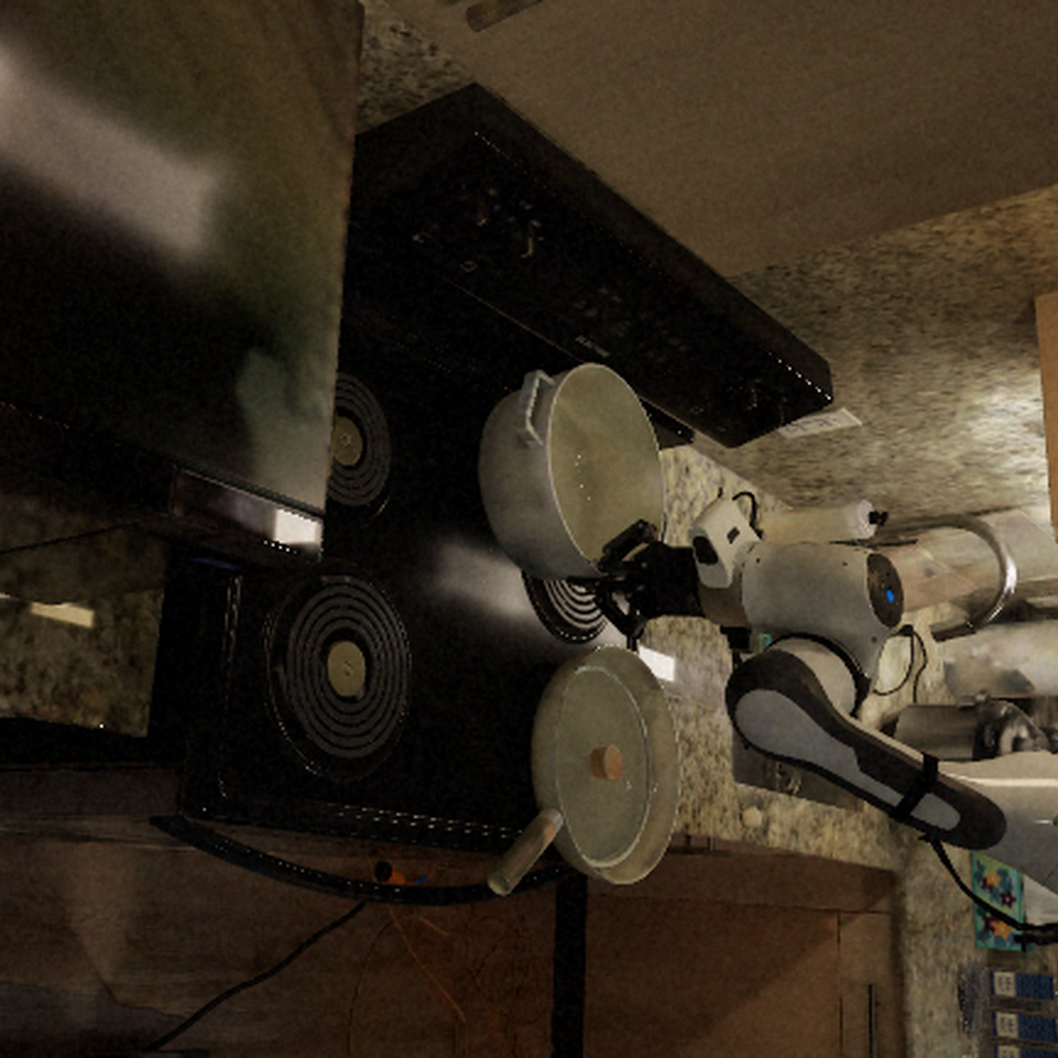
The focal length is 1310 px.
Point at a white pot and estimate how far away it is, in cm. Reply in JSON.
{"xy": [542, 510], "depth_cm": 139.9}
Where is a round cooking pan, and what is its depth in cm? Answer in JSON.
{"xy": [664, 816], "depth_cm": 168.7}
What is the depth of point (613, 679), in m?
1.678
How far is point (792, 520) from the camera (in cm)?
221.3
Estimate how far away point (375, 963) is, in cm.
263.4
